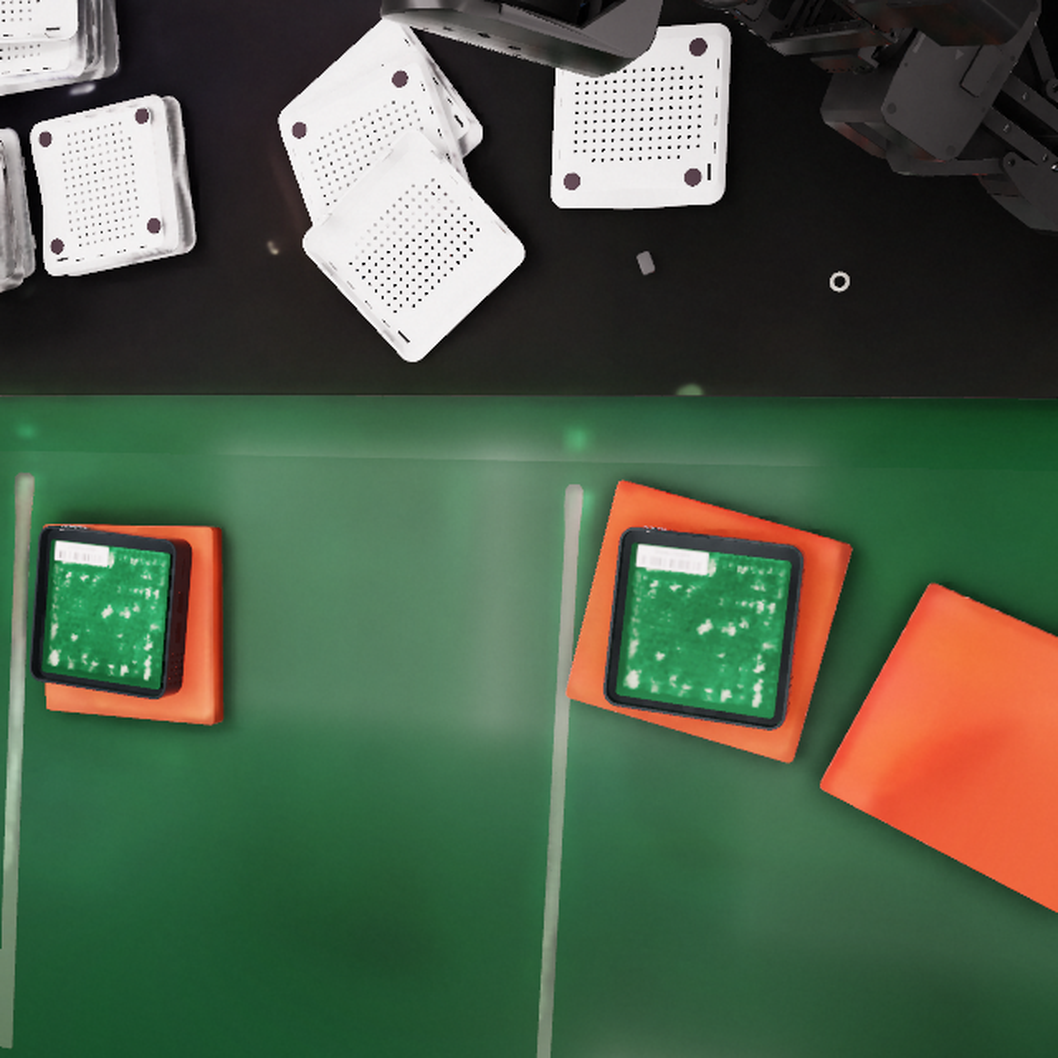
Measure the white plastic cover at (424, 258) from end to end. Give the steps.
Real span ~ 10.2 cm
Edge pixels: (353, 183), (473, 309)
Apparent span = sqrt((473 - 353)**2 + (309 - 183)**2) = 174 px
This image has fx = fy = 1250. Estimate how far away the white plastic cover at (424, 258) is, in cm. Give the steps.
Depth = focal length * real span / apparent span = 1250 * 10.2 / 174 = 73.3 cm
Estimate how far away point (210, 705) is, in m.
0.801
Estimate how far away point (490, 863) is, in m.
0.763
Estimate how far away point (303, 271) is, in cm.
78.8
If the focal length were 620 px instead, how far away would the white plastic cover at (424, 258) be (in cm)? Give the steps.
Depth = focal length * real span / apparent span = 620 * 10.2 / 174 = 36.3 cm
